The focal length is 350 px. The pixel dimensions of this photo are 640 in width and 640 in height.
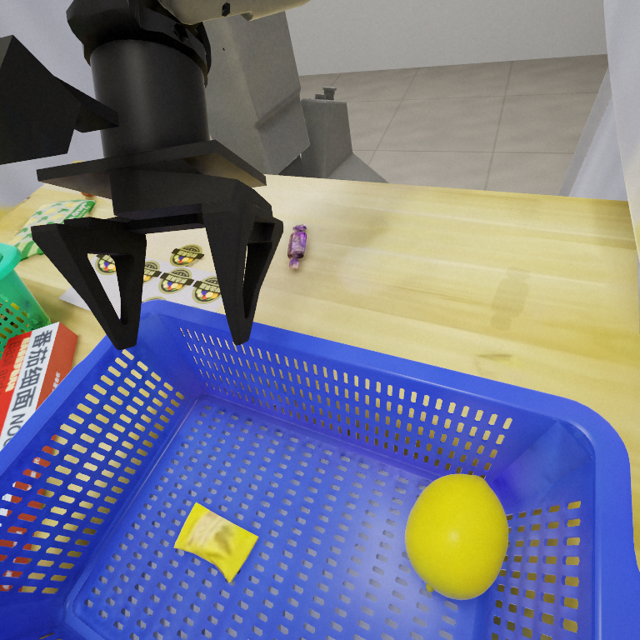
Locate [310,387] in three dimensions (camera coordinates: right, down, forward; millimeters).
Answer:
(-7, 51, 265)

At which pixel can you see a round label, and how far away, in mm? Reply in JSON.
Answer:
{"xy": [189, 257], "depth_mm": 499}

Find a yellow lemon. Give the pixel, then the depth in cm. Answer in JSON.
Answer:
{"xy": [454, 561], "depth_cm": 19.5}

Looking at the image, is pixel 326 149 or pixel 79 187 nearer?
pixel 79 187

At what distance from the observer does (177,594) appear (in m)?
0.26

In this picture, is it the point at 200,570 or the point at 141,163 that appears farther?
the point at 200,570

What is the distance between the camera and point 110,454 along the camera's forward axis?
285mm

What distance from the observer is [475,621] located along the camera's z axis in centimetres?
21.9

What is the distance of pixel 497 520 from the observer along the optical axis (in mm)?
207

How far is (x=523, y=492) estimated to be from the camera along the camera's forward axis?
8.65 inches

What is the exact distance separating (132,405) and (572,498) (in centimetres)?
31.0

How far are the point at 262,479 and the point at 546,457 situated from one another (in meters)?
0.21

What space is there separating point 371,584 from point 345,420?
110 mm

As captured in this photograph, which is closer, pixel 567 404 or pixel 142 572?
pixel 567 404

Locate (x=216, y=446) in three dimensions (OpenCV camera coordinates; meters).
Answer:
(-0.094, 0.115, 0.320)

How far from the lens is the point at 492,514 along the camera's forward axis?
0.681 feet

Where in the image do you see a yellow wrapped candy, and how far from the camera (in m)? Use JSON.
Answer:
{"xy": [219, 542], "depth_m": 0.266}

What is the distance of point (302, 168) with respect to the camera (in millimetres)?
899

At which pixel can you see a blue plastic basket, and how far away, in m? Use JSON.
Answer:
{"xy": [321, 507], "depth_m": 0.274}

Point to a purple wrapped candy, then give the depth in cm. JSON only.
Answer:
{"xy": [296, 245], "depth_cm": 45.3}

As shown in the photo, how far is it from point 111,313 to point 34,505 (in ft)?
0.79

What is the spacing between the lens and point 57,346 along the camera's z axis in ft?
1.33
